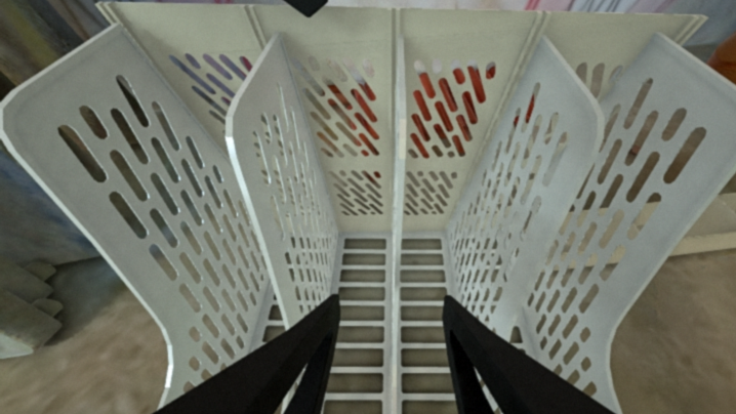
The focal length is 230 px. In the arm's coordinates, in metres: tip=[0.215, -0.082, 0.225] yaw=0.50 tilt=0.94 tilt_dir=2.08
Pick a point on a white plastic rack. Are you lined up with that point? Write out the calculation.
White plastic rack: at (85, 86)
Going straight down, the gripper lands at: (392, 336)
Gap right in the image ≈ -0.162 m
Gap up in the image ≈ 0.095 m
Image right, in the arm's axes = (cos(yaw), sin(yaw)) = (cos(0.50), sin(0.50)) = (0.878, 0.479)
Image up, in the arm's axes = (-sin(yaw), cos(yaw)) = (-0.479, 0.878)
Move = gap right * image right + gap up * image up = -0.162 * (0.878, 0.479) + 0.095 * (-0.479, 0.878) = (-0.188, 0.006) m
New position = tip + move = (0.215, -0.082) + (-0.188, 0.006) = (0.027, -0.076) m
Length of the move = sqrt((-0.188)^2 + 0.006^2) = 0.188 m
Lined up (within 0.02 m)? 0.188 >= 0.02, so no
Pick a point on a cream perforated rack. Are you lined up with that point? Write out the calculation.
Cream perforated rack: at (327, 27)
Going straight down, the gripper lands at: (392, 336)
Gap right in the image ≈ -0.041 m
Gap up in the image ≈ 0.144 m
Image right, in the arm's axes = (cos(yaw), sin(yaw)) = (cos(0.50), sin(0.50)) = (0.878, 0.479)
Image up, in the arm's axes = (-sin(yaw), cos(yaw)) = (-0.479, 0.878)
Move = gap right * image right + gap up * image up = -0.041 * (0.878, 0.479) + 0.144 * (-0.479, 0.878) = (-0.105, 0.107) m
New position = tip + move = (0.215, -0.082) + (-0.105, 0.107) = (0.110, 0.025) m
Length of the move = sqrt((-0.105)^2 + 0.107^2) = 0.150 m
Lined up (within 0.02 m)? 0.150 >= 0.02, so no
